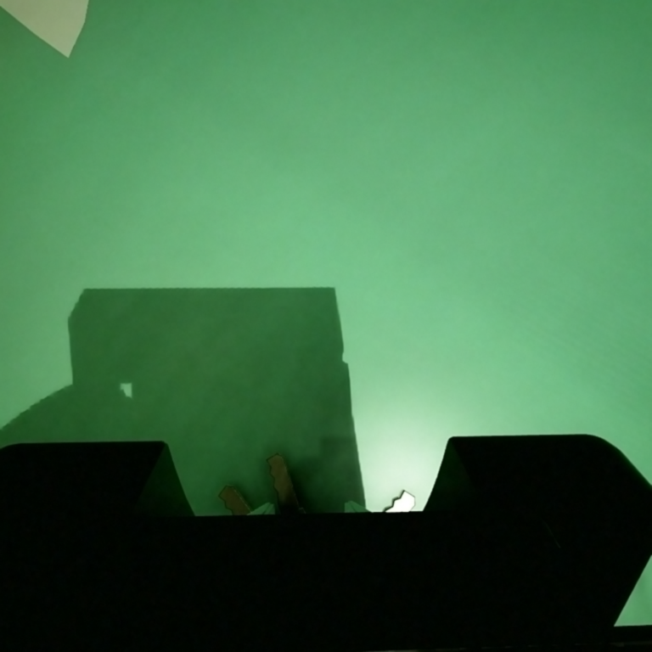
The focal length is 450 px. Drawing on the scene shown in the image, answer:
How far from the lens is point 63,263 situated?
0.580 ft

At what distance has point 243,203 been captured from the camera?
0.183 metres

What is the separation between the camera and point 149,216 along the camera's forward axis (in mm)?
181

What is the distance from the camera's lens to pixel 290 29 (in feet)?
0.651

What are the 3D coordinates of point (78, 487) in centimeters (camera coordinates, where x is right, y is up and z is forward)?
(-2.5, -1.6, 4.5)

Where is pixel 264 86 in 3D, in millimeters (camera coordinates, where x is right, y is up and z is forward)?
(-27, 104, 193)

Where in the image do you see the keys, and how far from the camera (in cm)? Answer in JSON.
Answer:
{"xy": [284, 485], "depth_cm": 16.1}

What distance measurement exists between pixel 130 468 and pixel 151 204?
6.23 inches

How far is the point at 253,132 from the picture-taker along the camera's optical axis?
0.189 meters

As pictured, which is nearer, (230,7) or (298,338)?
(298,338)

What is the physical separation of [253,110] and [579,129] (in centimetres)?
14.1

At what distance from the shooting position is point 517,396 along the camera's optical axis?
172 mm

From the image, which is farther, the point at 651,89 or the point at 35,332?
the point at 651,89

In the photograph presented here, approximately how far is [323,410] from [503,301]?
0.274 feet

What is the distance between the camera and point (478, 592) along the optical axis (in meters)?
0.036

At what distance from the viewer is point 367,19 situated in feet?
0.657

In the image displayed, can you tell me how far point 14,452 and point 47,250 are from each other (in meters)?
0.156
